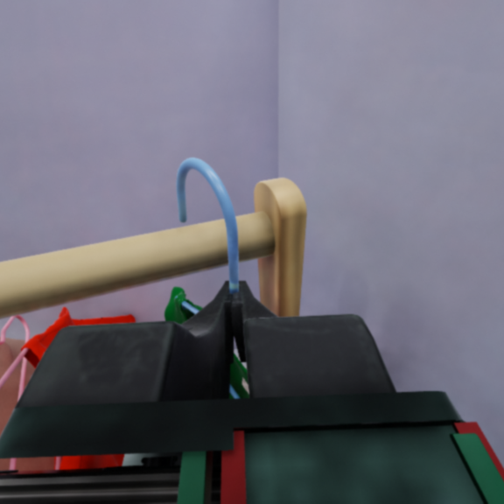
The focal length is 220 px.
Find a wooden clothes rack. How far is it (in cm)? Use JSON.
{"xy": [50, 289], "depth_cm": 11.2}
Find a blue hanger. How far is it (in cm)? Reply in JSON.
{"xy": [216, 180], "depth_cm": 9.2}
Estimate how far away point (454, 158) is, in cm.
22.3
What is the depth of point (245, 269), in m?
0.59
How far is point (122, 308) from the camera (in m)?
0.49
